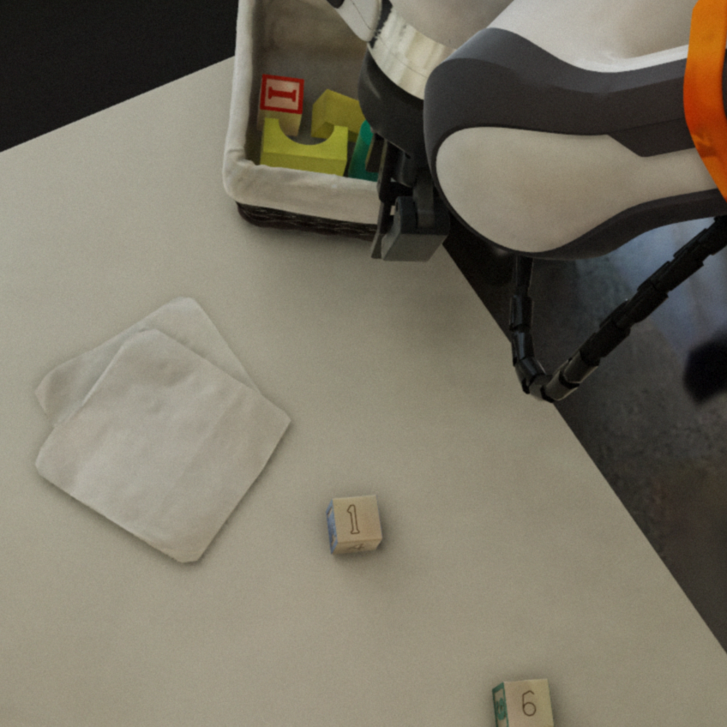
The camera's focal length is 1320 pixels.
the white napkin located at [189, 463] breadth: 0.12 metres
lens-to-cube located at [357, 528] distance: 0.85 metres
